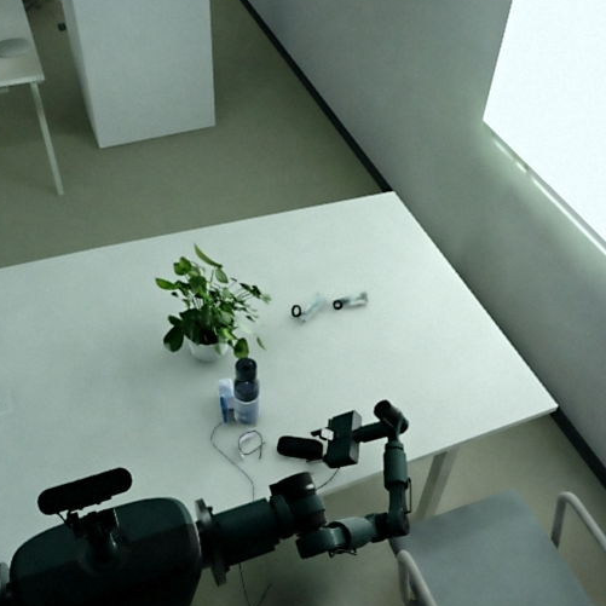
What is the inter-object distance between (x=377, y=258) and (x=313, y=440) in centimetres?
83.4

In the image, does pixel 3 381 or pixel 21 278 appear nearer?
pixel 3 381

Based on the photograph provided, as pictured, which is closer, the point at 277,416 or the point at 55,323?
the point at 277,416

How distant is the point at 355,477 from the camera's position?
2.02 meters

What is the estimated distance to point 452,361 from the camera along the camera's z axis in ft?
7.60

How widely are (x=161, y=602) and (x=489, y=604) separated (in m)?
1.15

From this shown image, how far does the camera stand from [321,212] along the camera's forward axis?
279.4 cm

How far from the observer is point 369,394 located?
87.08 inches

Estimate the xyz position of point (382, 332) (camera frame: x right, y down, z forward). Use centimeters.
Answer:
(26.3, 9.5, 238.8)

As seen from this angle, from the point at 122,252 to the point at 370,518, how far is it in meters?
1.39

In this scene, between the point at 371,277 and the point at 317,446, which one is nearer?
the point at 317,446

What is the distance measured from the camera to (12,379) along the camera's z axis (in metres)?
2.19

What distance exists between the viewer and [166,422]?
2.11m

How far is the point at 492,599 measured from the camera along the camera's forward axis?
2104 mm

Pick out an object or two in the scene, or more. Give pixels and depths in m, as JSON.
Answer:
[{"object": "black case", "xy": [298, 446], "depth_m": 2.037}, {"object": "drinking bottle", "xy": [248, 397], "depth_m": 2.015}, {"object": "green plant", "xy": [205, 335], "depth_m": 2.112}]

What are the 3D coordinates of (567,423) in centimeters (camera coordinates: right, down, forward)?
(107.9, 49.3, 298.7)

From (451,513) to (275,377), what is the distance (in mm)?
698

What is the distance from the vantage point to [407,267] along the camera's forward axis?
8.531 feet
